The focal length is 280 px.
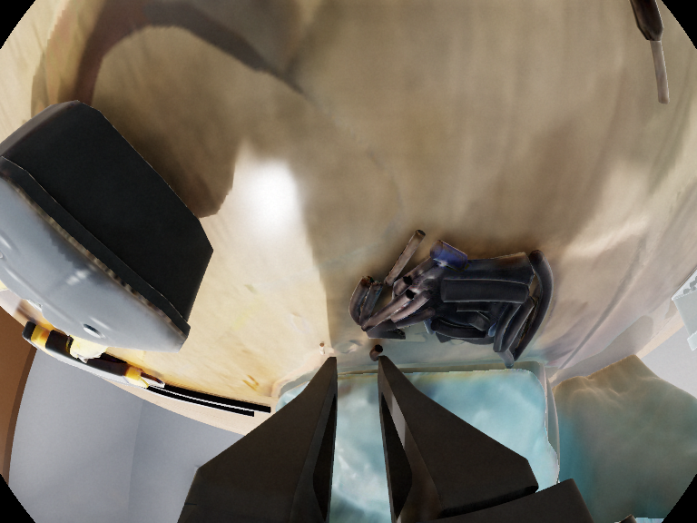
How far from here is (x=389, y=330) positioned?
0.304 ft

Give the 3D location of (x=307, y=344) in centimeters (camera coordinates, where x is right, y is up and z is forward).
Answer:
(-1.6, -3.3, 10.7)

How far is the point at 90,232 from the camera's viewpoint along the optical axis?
24 millimetres

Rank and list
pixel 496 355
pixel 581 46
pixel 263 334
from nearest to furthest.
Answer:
1. pixel 581 46
2. pixel 263 334
3. pixel 496 355

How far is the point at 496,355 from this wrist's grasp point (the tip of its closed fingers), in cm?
7.5

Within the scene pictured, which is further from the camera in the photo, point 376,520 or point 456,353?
point 456,353

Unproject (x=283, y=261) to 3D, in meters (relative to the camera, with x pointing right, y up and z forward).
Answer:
(-0.016, 0.000, 0.068)

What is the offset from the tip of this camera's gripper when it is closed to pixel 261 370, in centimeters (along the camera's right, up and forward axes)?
(-5.0, -1.4, 2.6)

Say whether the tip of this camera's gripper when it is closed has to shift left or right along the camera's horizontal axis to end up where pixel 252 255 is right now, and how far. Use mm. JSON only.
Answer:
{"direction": "left", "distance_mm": 27}

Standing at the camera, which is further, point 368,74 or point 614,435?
point 614,435

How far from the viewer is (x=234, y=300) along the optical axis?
0.082m

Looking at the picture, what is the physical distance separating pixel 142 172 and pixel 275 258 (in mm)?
39

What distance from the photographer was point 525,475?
3.2 centimetres

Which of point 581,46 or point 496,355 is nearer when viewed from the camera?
point 581,46

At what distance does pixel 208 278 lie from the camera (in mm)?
74

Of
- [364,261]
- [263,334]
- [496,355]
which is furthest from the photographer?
[496,355]

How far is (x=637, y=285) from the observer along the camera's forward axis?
0.082 meters

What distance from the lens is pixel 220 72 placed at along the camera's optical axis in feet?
0.110

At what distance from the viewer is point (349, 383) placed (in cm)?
12.1

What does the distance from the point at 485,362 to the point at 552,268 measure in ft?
0.271

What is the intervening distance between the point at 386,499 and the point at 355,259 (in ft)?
0.321

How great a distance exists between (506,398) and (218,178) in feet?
0.485

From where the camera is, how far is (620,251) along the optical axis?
0.211ft

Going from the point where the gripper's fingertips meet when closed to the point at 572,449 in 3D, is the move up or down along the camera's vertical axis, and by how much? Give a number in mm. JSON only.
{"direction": "down", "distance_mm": 58}

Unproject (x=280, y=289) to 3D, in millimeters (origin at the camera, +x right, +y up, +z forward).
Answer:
(-19, -8, 77)

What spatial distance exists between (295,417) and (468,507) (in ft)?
0.143
